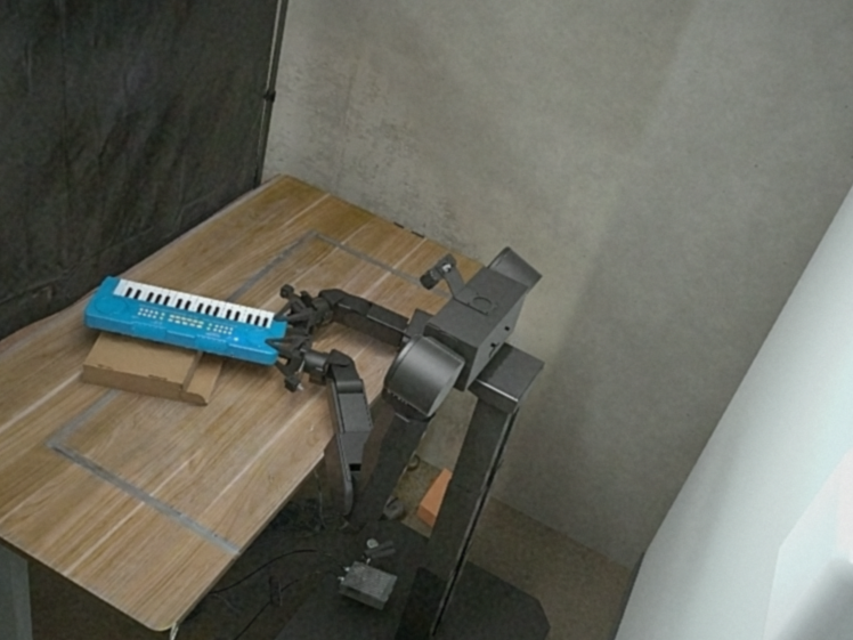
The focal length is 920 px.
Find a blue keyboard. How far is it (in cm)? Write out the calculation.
Pixel: (212, 317)
Edges: (91, 299), (267, 338)
Apparent size = √((267 − 91)² + (338 − 299)²) = 180 px
Physical size ≈ 39.5 cm
Depth = focal length × physical size ÷ apparent size = 920 × 39.5 ÷ 180 = 201.9 cm
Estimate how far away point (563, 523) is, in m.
3.165
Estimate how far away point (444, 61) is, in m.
2.532
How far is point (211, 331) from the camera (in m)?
2.074
